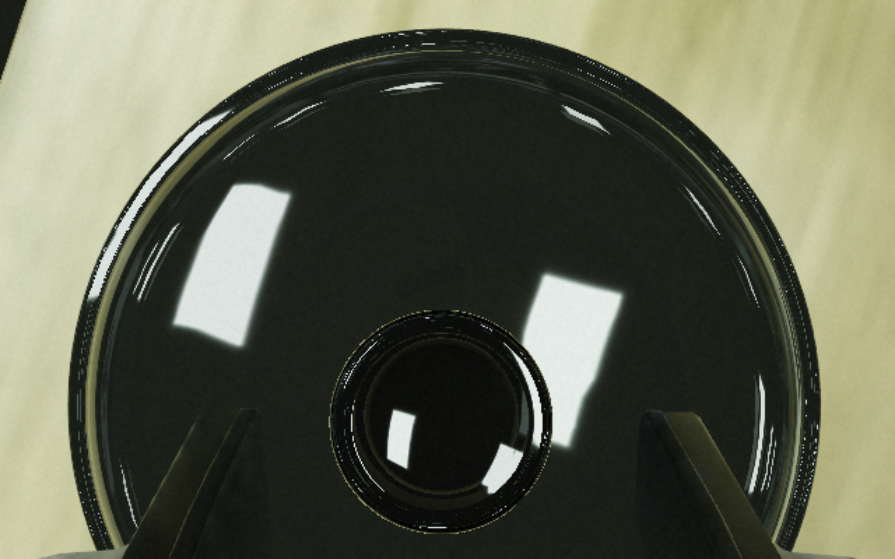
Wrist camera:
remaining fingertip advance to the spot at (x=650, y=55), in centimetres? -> Approximately 14.0 centimetres.
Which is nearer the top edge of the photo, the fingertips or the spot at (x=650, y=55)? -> The spot at (x=650, y=55) is closer to the top edge than the fingertips.
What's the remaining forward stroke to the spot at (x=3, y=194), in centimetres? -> 12.9 centimetres or so.
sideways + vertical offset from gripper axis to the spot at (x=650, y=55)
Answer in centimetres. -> Move the gripper 5.1 centimetres to the right and 4.1 centimetres up.
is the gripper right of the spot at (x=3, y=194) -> yes
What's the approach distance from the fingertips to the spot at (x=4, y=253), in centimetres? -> Close to 12.4 centimetres.
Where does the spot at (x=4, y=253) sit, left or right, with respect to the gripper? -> Left for the spot at (x=4, y=253).
